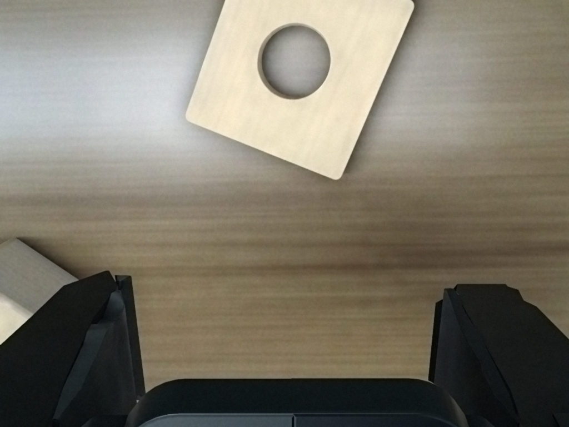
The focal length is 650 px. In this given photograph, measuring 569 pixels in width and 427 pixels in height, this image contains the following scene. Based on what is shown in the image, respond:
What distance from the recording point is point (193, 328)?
188mm

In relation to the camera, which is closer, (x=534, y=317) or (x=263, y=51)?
(x=534, y=317)

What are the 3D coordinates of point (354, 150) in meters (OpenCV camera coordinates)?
(0.019, -0.017, 0.173)

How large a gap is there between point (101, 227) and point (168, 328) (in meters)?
0.035

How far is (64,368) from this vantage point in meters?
0.083

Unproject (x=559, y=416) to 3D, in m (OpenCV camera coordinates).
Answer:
(0.032, 0.023, 0.075)

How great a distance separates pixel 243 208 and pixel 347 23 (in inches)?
2.21

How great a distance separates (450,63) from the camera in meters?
0.166

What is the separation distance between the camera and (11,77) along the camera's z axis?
17.5cm

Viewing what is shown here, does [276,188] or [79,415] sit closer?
[79,415]

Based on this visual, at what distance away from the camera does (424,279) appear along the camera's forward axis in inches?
7.05

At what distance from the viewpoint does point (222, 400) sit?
0.132 feet

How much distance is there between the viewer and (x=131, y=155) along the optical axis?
0.583 ft

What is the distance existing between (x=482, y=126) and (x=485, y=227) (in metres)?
0.027

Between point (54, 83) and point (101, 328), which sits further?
point (54, 83)

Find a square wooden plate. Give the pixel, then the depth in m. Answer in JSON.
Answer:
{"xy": [351, 29], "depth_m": 0.157}

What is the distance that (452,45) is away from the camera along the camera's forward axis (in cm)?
16.5

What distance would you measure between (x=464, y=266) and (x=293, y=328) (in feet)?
0.166
